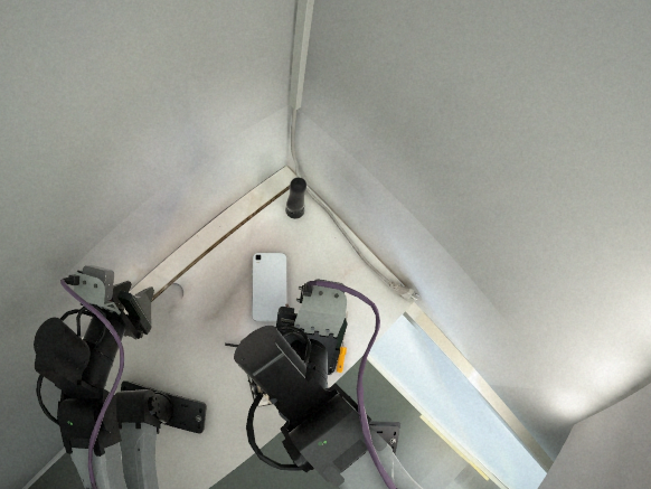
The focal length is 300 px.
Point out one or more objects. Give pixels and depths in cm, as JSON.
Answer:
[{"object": "grey power cord", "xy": [403, 292], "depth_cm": 65.3}, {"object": "black rounded cylinder", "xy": [295, 213], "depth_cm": 67.1}]

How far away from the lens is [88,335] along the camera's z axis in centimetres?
31.7

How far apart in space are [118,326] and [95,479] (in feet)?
0.729

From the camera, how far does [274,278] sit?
636mm

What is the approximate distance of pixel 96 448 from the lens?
0.227 metres

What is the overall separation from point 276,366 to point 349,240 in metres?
0.455

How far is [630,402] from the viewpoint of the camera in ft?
0.795

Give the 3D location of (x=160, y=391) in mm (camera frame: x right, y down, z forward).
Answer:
(-346, 304, 513)

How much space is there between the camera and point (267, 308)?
0.614m

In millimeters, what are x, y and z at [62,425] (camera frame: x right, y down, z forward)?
(-334, 226, 226)

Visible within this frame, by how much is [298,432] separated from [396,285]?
18.04 inches

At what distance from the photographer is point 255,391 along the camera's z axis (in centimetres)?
55.8

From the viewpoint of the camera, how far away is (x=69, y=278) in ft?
0.914

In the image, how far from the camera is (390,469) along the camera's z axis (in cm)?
21.5

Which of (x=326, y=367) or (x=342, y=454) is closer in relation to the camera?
(x=342, y=454)

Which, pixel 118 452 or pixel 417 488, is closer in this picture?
pixel 417 488

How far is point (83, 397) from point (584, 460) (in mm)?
781

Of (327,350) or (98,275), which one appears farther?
(327,350)
